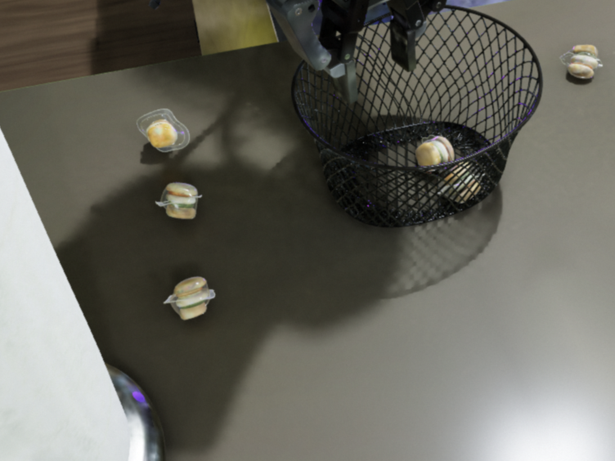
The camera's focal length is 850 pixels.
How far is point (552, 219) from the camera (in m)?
0.698
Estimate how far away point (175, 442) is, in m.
0.577
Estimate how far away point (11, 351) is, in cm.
38.9
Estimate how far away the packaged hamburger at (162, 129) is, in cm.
76.1
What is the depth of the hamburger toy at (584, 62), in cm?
80.1
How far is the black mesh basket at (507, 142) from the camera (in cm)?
67.6
